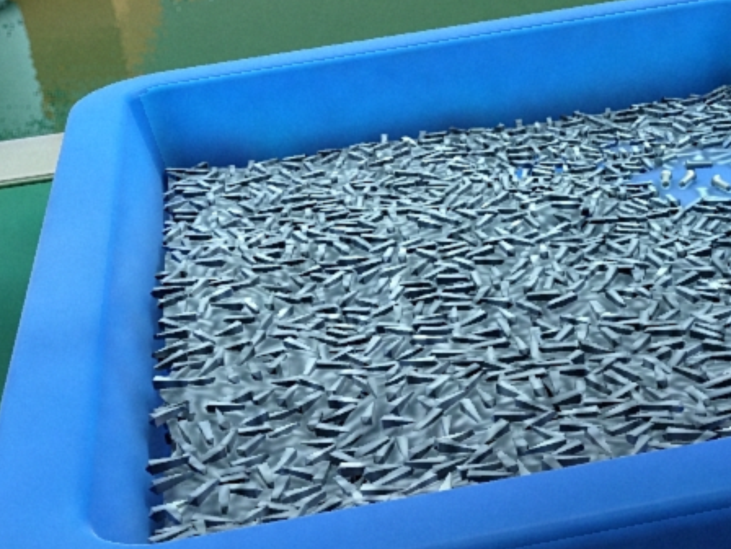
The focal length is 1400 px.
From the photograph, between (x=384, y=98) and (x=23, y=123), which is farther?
(x=23, y=123)

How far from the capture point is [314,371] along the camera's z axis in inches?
8.77

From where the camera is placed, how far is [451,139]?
0.331 m

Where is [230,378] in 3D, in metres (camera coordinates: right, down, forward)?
(-0.021, 0.016, 0.216)

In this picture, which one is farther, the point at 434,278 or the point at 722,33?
the point at 722,33

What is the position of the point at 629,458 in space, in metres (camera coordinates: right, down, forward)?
(0.029, 0.020, 0.150)

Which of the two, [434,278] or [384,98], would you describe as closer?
[434,278]

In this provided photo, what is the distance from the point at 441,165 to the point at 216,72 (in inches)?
2.30

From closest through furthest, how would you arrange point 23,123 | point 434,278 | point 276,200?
point 434,278
point 276,200
point 23,123

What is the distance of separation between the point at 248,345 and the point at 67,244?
1.40 inches

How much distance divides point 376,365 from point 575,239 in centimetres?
6.1

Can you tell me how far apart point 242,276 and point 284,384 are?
0.045 m

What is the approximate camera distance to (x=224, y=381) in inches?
8.53

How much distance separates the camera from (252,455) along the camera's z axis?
0.199 m

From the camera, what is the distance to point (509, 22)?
0.339 m

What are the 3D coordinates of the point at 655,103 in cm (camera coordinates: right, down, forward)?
(6.9, -4.1, 33.5)

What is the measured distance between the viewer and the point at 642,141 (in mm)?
320

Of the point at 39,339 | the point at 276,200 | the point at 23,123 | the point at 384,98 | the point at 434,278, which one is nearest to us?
the point at 39,339

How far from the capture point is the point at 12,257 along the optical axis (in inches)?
12.53

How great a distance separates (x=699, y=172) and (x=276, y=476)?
0.143m

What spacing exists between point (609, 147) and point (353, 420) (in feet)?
0.452

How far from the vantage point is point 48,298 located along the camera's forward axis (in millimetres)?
215

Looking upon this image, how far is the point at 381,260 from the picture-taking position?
260mm
